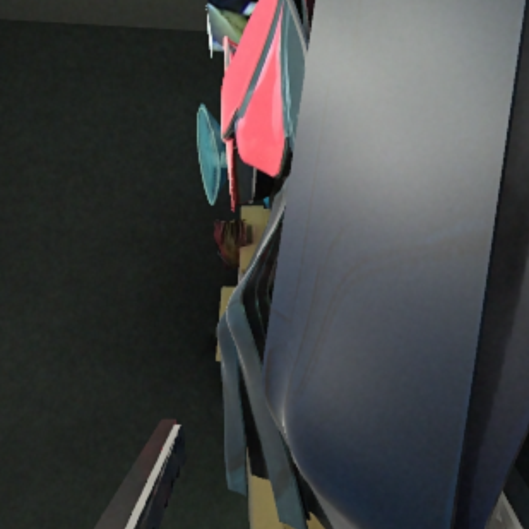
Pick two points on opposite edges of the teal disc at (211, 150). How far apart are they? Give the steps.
Physical size: about 28.2 cm
Edges: (204, 106), (219, 194)
Size in pixels = sqrt((219 - 204)^2 + (194 - 106)^2) = 89 px
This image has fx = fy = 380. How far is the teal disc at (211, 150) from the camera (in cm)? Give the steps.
Depth = focal length * physical size / size in pixels = 380 * 28.2 / 89 = 120.4 cm
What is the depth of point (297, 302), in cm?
13.6
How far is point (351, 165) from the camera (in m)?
0.11
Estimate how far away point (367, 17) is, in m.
0.11
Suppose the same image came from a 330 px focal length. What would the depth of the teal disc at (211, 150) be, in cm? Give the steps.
Depth = focal length * physical size / size in pixels = 330 * 28.2 / 89 = 104.6 cm
